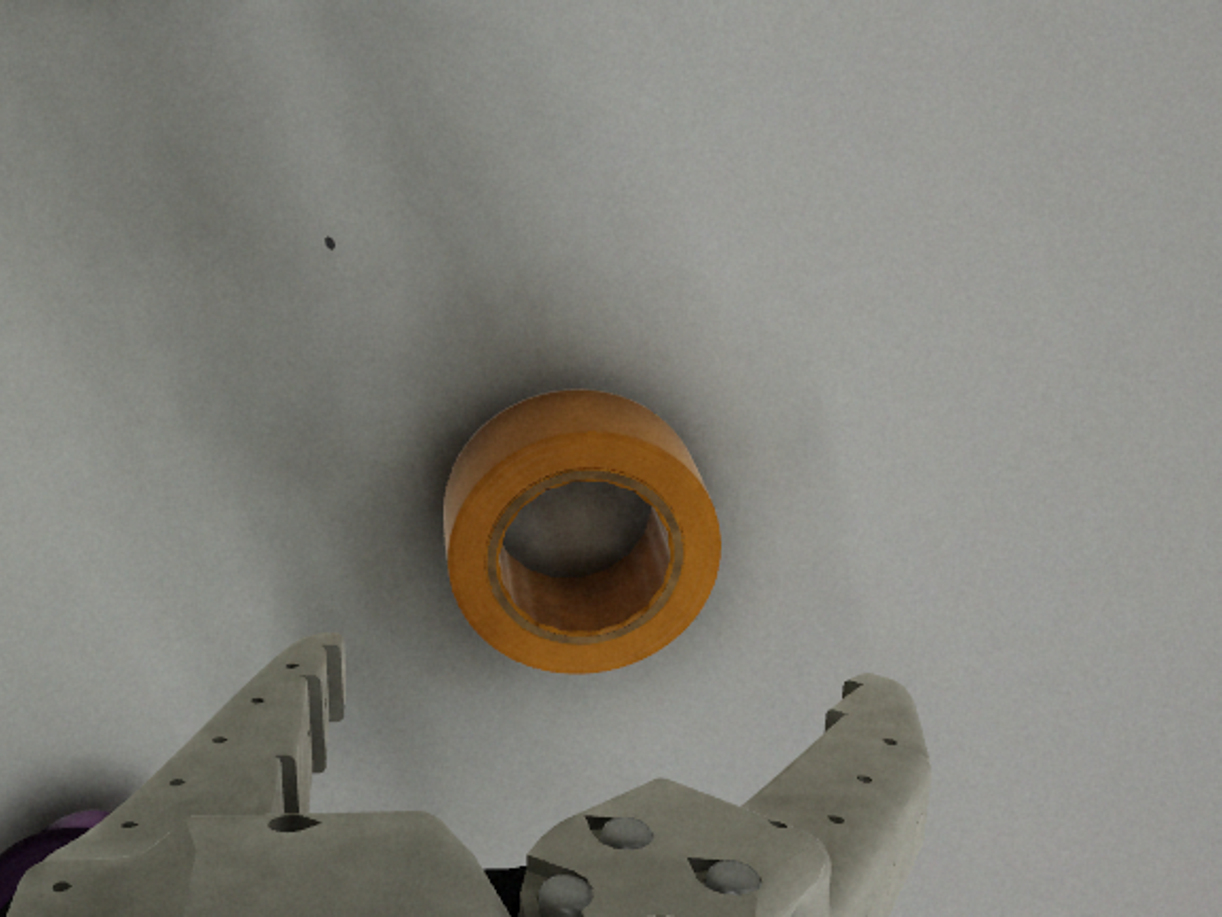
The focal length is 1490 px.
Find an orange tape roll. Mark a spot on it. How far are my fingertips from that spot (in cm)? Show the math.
Where the fingertips would meet: at (443, 649), depth ≈ 20.4 cm
Orange tape roll: at (618, 616), depth ≈ 23.2 cm
Ahead = object depth - fingertip depth = 23.2 - 20.4 = 2.8 cm
Right of the fingertips ≈ 2.8 cm
Down from the fingertips ≈ -0.2 cm
Distance = sqrt(ahead^2 + right^2 + down^2) = sqrt(2.8^2 + 2.8^2 + (-0.2)^2) = 4.0 cm
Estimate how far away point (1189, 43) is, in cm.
21.3
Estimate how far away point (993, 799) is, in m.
0.266
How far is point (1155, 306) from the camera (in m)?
0.229
